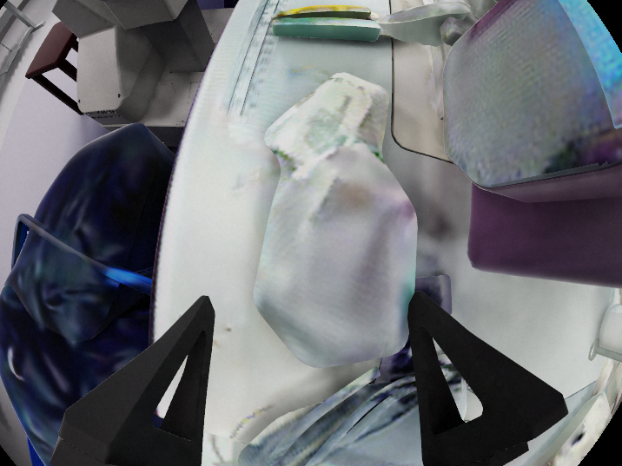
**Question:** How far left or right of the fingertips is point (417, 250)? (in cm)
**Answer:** Right by 6.5 cm.

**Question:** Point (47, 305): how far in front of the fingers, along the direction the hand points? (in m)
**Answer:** 0.066 m.

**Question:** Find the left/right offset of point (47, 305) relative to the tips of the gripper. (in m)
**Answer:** Left by 0.410 m.

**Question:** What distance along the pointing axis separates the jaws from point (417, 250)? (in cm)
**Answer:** 4.0 cm.

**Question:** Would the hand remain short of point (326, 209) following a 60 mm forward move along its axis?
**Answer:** No.

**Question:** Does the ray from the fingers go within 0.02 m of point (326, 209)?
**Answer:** No.

